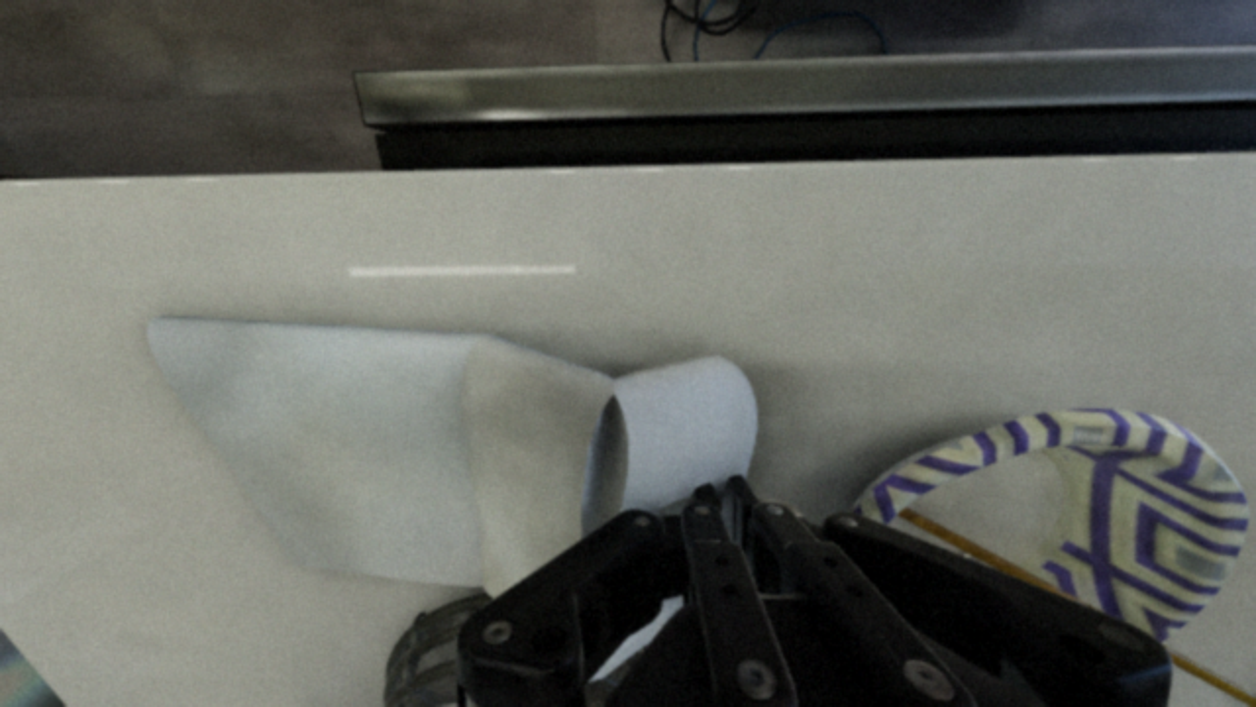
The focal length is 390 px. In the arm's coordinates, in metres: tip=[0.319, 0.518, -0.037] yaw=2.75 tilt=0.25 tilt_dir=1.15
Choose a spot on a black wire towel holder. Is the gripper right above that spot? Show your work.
Black wire towel holder: at (420, 682)
Where the gripper would land: (700, 461)
Gap right in the picture ≈ -0.129 m
Gap up in the picture ≈ -0.103 m
Picture right, in the arm's axes = (cos(yaw), sin(yaw)) = (cos(2.75), sin(2.75)) = (-0.924, 0.382)
Picture up, in the arm's axes = (-sin(yaw), cos(yaw)) = (-0.382, -0.924)
Move = gap right · picture right + gap up · picture up = -0.129 · (-0.924, 0.382) + (-0.103) · (-0.382, -0.924) = (0.159, 0.046) m
New position = tip + move = (0.319, 0.518) + (0.159, 0.046) = (0.478, 0.564) m
Length of the move = √(0.159² + 0.046²) = 0.166 m
Lined up (within 0.02 m)? 0.166 ≥ 0.02, so no
